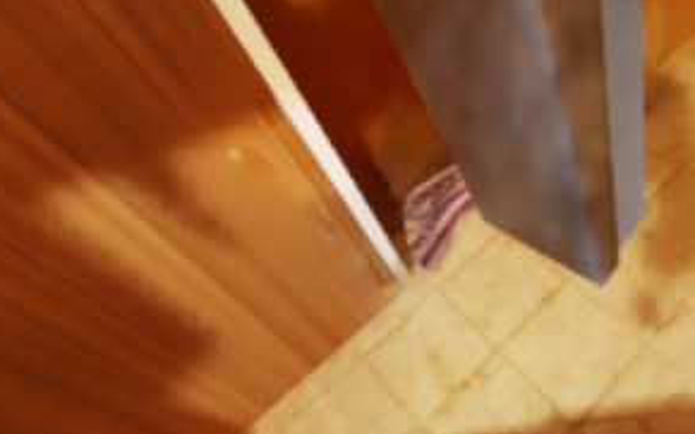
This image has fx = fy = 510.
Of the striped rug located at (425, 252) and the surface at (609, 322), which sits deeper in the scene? The striped rug located at (425, 252) sits farther back.
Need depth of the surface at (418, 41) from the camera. The surface at (418, 41) sits about 0.047 meters away.
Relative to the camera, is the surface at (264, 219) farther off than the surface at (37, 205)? Yep.
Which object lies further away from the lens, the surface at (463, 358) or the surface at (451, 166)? It's the surface at (451, 166).
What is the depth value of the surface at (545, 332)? Around 0.969 meters.
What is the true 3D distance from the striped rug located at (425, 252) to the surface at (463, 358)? Roughly 0.267 meters.
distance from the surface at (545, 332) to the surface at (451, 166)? Roughly 0.467 meters.
